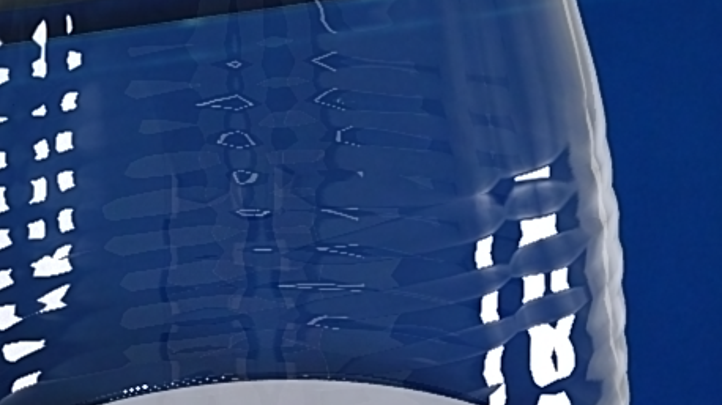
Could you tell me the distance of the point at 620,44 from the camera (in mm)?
192

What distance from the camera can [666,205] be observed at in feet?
0.66

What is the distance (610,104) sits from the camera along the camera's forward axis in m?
0.19

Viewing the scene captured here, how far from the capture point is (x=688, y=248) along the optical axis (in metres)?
0.20

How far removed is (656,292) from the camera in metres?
0.20

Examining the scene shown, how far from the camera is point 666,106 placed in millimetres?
197

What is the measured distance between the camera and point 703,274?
205 mm

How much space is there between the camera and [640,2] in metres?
0.19
